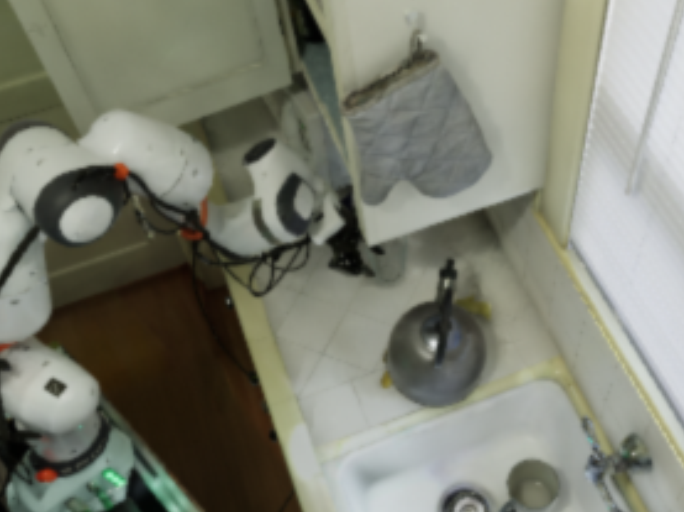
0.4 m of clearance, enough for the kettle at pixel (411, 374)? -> Yep.
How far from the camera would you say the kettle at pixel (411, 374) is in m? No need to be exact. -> Maybe 1.6 m.
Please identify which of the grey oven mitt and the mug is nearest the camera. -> The grey oven mitt, I think.
